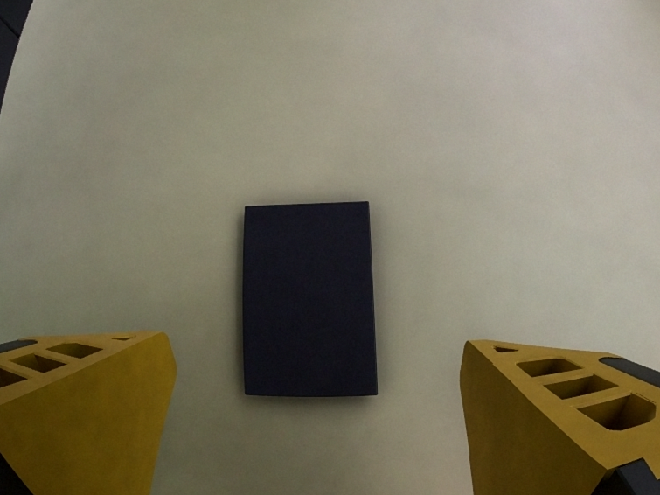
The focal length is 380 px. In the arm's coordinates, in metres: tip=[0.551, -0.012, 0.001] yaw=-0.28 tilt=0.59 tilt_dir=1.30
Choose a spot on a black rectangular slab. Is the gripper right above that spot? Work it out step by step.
Black rectangular slab: at (293, 328)
Going straight down, the gripper lands at: (325, 345)
Offset right in the picture ~ -0.011 m
Offset up in the picture ~ 0.006 m
Picture right, in the arm's axes = (cos(yaw), sin(yaw)) = (cos(-0.28), sin(-0.28)) = (0.961, -0.276)
Picture up, in the arm's axes = (-sin(yaw), cos(yaw)) = (0.276, 0.961)
Move = offset right * picture right + offset up * picture up = -0.011 * (0.961, -0.276) + 0.006 * (0.276, 0.961) = (-0.009, 0.009) m
New position = tip + move = (0.551, -0.012) + (-0.009, 0.009) = (0.542, -0.003) m
Length of the move = sqrt((-0.009)**2 + 0.009**2) = 0.013 m
Lined up (within 0.02 m)? 0.013 < 0.02, so yes
